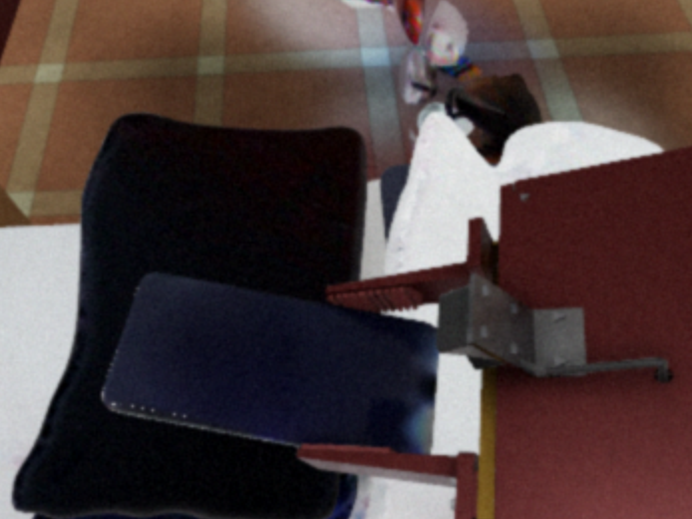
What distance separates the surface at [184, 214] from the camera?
41.3 centimetres

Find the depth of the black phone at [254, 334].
27.3 centimetres

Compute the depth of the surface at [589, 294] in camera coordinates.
21.3 centimetres

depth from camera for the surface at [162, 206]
41.6 centimetres

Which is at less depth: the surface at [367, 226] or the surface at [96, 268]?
the surface at [96, 268]

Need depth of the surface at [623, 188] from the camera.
23.1 centimetres

